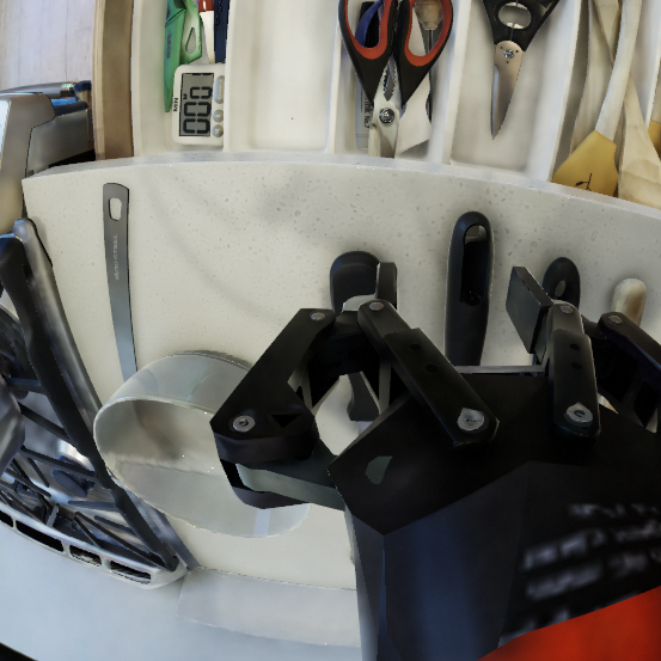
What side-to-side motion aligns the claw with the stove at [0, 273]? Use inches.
left by 12.0in
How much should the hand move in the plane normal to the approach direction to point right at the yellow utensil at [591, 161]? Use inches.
right by 5.7in, up by 1.8in
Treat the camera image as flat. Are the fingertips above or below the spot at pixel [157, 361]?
above
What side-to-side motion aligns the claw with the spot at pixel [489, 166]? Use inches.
right by 2.7in
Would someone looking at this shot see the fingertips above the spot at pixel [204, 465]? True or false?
true
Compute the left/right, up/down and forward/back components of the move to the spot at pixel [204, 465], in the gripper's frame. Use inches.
left by 8.0in, down by 8.7in, forward by 2.2in
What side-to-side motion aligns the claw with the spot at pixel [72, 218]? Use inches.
left by 9.8in
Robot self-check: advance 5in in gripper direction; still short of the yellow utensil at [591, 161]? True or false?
true
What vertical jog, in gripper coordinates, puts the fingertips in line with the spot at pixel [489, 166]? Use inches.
up by 0.9in
